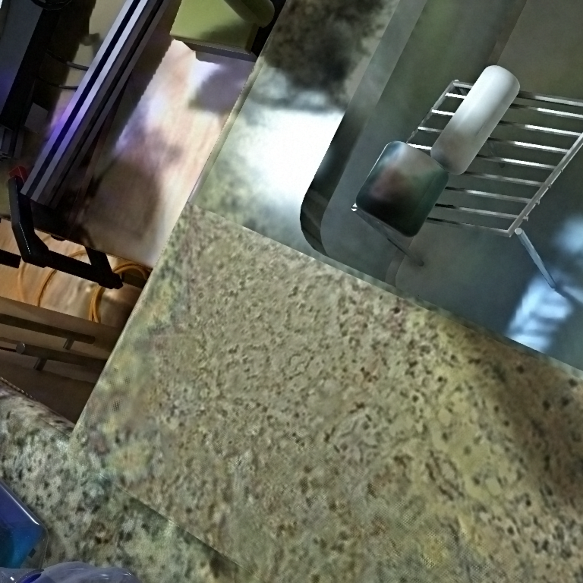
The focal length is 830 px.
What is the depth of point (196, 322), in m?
0.616
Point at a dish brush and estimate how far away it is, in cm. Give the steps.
Location: (419, 186)
Edge pixels: (377, 221), (496, 65)
Apparent size = √((496 - 377)² + (221 - 65)²) = 196 px
True size ≈ 14.1 cm
Depth = focal length · true size / apparent size = 830 · 14.1 / 196 = 59.7 cm
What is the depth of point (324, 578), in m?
0.543
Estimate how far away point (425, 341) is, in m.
0.555
